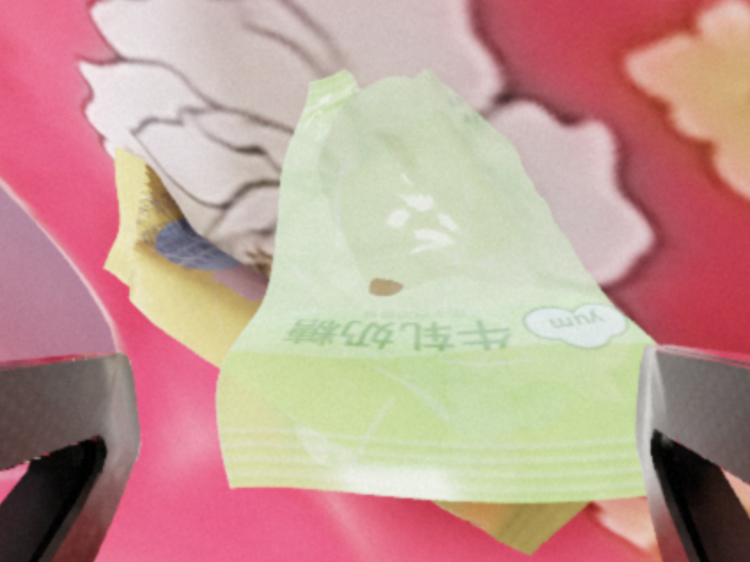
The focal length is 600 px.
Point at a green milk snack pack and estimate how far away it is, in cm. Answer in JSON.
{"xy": [518, 382], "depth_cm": 9.9}
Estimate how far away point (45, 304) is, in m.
0.160
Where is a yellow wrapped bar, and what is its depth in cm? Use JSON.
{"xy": [156, 247], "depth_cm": 11.6}
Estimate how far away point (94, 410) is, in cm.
6.5
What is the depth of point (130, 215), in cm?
12.7
